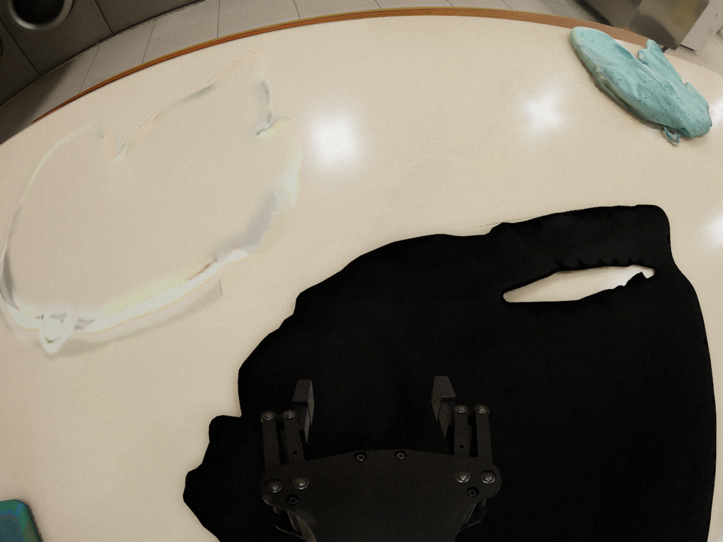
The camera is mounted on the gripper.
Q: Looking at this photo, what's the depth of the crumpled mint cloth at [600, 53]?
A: 0.353 metres
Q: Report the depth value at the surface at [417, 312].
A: 0.245 metres
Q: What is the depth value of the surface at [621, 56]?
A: 0.366 metres
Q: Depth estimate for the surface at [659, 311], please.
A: 0.250 metres
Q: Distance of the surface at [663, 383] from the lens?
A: 0.224 metres
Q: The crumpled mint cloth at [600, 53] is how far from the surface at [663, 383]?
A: 0.464 metres
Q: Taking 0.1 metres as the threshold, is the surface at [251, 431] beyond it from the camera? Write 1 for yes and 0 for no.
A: 1
